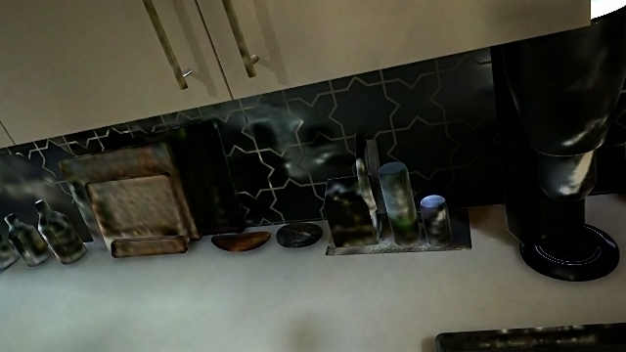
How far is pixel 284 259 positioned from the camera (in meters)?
0.991

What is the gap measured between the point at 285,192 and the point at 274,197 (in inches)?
1.36

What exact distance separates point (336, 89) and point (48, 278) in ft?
3.206

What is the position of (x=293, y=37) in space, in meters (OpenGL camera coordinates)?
(-0.024, 0.171, -0.537)

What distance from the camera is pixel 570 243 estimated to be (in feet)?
2.541

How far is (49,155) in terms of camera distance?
1205 mm

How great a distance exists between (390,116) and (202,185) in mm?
500

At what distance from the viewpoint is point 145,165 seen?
107.8 cm

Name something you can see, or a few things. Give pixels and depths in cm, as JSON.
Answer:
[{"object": "shaker", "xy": [428, 209], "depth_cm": 84.4}, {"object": "tall cylindrical container", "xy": [410, 228], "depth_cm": 88.7}, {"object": "glossy black box", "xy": [352, 220], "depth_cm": 92.8}, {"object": "cutting board", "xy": [82, 171], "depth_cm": 114.1}]

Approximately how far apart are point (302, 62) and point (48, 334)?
895 mm

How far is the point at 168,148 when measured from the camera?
104.0 cm

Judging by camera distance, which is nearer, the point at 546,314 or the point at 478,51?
the point at 546,314

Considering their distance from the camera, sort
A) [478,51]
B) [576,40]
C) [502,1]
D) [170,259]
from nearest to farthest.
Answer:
[502,1] → [576,40] → [478,51] → [170,259]

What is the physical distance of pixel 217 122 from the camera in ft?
3.338

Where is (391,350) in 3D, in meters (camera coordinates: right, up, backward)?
(0.126, -0.280, -0.697)

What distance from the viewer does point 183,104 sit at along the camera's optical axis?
0.624m

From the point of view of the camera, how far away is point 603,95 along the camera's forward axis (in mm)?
571

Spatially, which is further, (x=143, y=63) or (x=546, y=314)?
(x=546, y=314)
